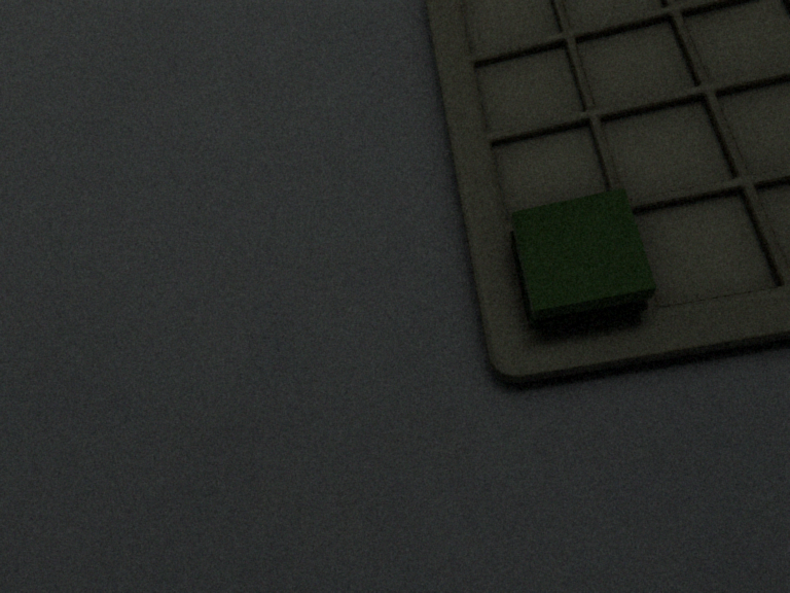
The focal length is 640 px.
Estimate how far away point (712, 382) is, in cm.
14.0
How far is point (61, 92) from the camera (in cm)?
23.0
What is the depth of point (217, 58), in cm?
21.9
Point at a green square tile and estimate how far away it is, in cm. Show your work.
Position in the image: (581, 253)
Edges: (523, 267), (641, 242)
Size in pixels = √((641 − 523)² + (267 − 242)²) = 121 px
Actual size ≈ 2.5 cm
Distance from the camera = focal length × actual size / size in pixels = 640 × 2.5 / 121 = 13.2 cm
